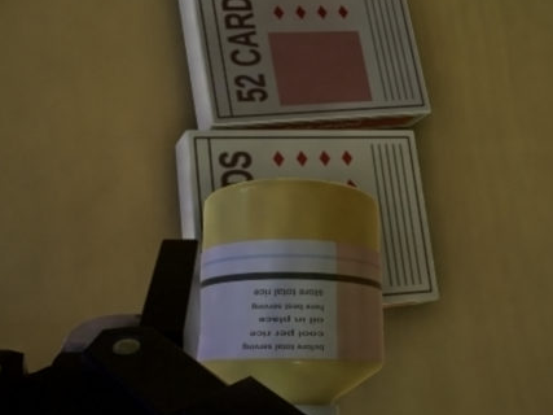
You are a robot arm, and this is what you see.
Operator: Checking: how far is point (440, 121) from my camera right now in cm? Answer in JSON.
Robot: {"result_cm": 32.9}
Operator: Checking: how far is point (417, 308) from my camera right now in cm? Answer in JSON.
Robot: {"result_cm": 30.7}
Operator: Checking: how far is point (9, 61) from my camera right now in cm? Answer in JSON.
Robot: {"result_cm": 27.6}
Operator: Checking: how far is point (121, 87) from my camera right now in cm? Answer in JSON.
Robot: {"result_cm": 28.7}
